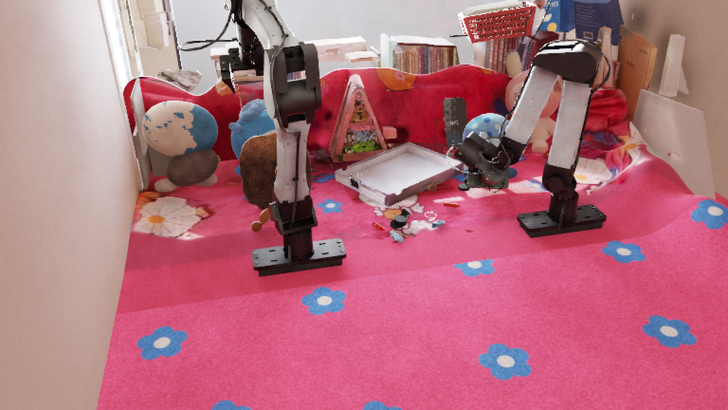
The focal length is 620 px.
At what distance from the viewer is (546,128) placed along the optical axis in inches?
71.83

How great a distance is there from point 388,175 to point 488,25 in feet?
1.82

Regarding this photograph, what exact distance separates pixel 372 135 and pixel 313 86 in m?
0.70

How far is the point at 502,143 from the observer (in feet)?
4.61

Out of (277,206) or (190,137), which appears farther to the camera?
(190,137)

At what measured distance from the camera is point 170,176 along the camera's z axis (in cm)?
164.4

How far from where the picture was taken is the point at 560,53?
125.4cm

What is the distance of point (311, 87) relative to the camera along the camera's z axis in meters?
1.12

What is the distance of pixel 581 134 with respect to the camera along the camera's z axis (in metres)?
1.35

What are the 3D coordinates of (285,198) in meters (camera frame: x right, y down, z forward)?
(-0.158, -0.012, 1.256)

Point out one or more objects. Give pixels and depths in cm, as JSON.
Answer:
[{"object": "white cardboard tray", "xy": [411, 161], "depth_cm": 180.4}, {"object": "red plastic basket", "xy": [506, 18], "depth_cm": 185.0}]

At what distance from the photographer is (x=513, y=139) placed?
1394 mm

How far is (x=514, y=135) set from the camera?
1389mm

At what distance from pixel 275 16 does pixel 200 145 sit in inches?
23.19

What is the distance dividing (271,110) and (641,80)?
1.15m

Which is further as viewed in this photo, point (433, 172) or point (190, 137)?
point (433, 172)

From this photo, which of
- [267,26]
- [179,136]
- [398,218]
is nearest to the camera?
[267,26]

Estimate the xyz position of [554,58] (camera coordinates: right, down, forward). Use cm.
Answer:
(38.6, -29.7, 126.4)
